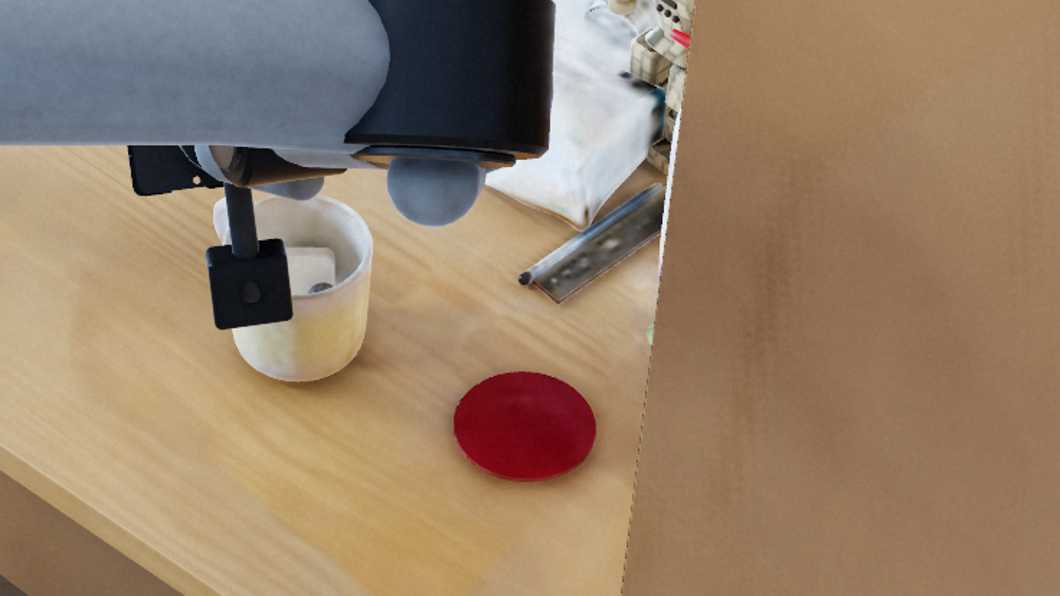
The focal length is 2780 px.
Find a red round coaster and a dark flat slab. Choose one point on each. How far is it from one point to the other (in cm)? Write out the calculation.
Red round coaster: pixel (513, 445), depth ≈ 164.5 cm
Dark flat slab: pixel (617, 238), depth ≈ 177.0 cm
Offset in the image plane ≈ 13.4 cm
Depth offset = 177.0 - 164.5 = 12.5 cm
Straight-line distance = sqrt(offset in the image plane^2 + depth offset^2) = sqrt(13.4^2 + 12.5^2) = 18.3 cm
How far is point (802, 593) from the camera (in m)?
1.321
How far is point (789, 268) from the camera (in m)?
1.195
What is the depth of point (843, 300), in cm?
118.5
